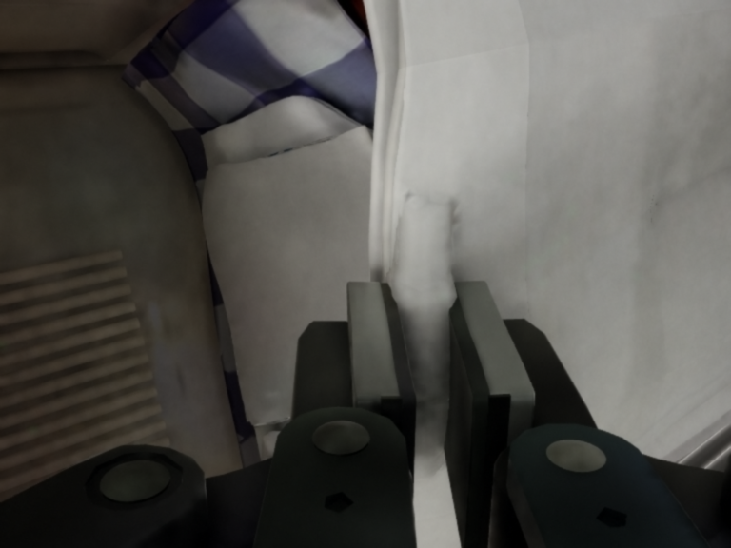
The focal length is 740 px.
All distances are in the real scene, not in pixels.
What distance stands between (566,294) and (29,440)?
384 millimetres

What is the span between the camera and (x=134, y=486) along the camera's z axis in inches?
2.36

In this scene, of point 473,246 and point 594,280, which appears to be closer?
point 473,246

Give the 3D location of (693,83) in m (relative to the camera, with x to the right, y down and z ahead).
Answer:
(0.067, -0.039, 0.151)

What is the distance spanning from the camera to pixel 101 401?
45.7 centimetres

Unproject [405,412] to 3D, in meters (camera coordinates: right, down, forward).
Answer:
(0.004, 0.014, 0.076)

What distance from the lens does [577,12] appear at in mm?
122

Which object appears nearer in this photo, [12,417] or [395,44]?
[395,44]

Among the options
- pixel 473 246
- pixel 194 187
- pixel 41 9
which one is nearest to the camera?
pixel 473 246

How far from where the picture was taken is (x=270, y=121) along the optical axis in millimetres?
365

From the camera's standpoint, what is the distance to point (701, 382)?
183 mm

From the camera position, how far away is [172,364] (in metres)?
0.488

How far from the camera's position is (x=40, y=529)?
0.055 metres

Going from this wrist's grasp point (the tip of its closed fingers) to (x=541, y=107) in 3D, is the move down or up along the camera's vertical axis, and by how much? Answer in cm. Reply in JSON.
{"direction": "up", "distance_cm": 3.5}

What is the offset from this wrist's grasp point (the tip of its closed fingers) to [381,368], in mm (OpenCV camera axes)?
(-6, 1, -32)

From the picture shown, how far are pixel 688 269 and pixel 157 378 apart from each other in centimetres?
38.1

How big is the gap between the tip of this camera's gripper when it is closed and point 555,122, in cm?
4.1

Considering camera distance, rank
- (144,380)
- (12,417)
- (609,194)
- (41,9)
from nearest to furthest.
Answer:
(609,194) < (41,9) < (12,417) < (144,380)

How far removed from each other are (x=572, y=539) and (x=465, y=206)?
59mm

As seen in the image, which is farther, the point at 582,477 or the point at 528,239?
the point at 528,239

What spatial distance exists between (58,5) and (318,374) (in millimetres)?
349

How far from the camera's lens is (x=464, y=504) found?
0.274ft

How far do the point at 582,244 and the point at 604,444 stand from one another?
76 mm

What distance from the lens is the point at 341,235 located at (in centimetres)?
33.8

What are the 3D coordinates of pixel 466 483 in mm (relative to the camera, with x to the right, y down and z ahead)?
(11, 23, 81)

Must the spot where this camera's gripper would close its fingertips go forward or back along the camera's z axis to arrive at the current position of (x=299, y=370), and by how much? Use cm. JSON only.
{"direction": "back", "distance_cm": 2.3}

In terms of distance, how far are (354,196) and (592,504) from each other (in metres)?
0.274
